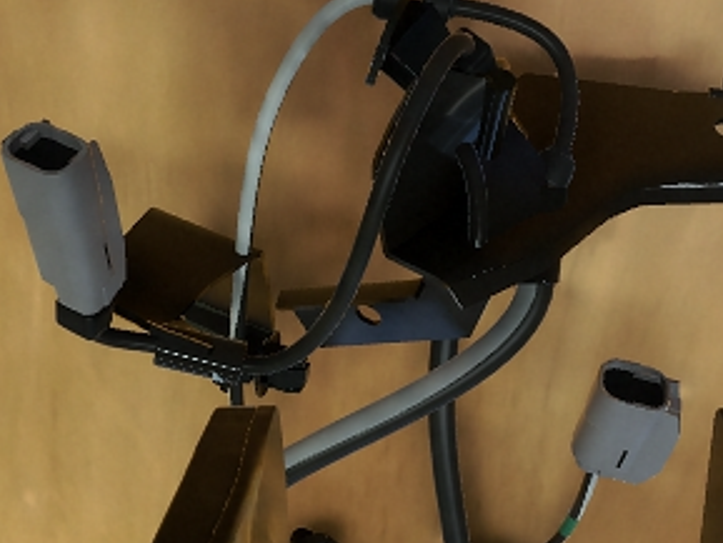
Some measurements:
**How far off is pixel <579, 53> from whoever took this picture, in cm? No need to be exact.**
28 cm from the camera.

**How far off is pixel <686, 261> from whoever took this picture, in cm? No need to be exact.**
30 cm from the camera.

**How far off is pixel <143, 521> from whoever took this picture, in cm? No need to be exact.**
34 cm from the camera.

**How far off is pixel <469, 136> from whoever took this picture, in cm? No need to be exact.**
21 cm from the camera.

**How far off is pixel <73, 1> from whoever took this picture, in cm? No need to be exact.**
28 cm from the camera.

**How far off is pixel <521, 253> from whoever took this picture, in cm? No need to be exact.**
22 cm from the camera.

